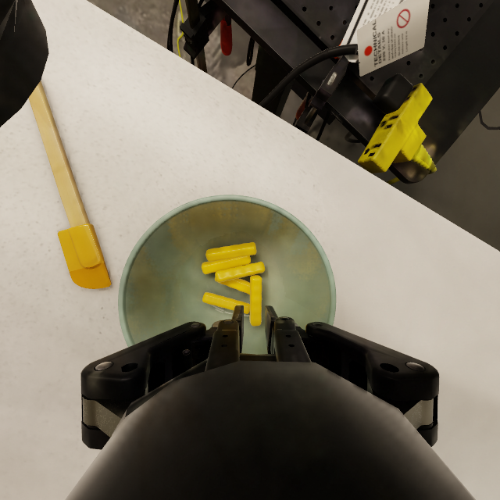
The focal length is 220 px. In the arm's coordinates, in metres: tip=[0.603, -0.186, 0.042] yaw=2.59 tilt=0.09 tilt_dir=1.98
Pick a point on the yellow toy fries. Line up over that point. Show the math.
Yellow toy fries: pixel (216, 301)
Going straight down, the gripper lands at: (248, 293)
Offset right in the picture ≈ -0.034 m
Offset up in the picture ≈ -0.007 m
Picture right, in the arm's axes = (cos(yaw), sin(yaw)) = (cos(2.59), sin(2.59)) = (-0.852, 0.524)
Picture up, in the arm's axes = (-sin(yaw), cos(yaw)) = (-0.524, -0.852)
Move = offset right × picture right + offset up × picture up = -0.034 × (-0.852, 0.524) + (-0.007) × (-0.524, -0.852) = (0.033, -0.012) m
Target = tip + move = (0.603, -0.186) + (0.033, -0.012) = (0.636, -0.198) m
Distance to move = √(0.033² + (-0.012)²) = 0.035 m
Lined up to begin with (within 0.02 m)? 0.035 ≥ 0.02, so no
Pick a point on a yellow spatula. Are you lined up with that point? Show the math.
Yellow spatula: pixel (77, 237)
Going straight down, the gripper lands at: (248, 293)
Offset right in the picture ≈ -0.179 m
Offset up in the picture ≈ 0.061 m
Picture right, in the arm's axes = (cos(yaw), sin(yaw)) = (cos(2.59), sin(2.59)) = (-0.852, 0.524)
Picture up, in the arm's axes = (-sin(yaw), cos(yaw)) = (-0.524, -0.852)
Move = offset right × picture right + offset up × picture up = -0.179 × (-0.852, 0.524) + 0.061 × (-0.524, -0.852) = (0.121, -0.146) m
Target = tip + move = (0.603, -0.186) + (0.121, -0.146) = (0.724, -0.332) m
Distance to move = √(0.121² + (-0.146)²) = 0.190 m
Lined up (within 0.02 m)? 0.190 ≥ 0.02, so no
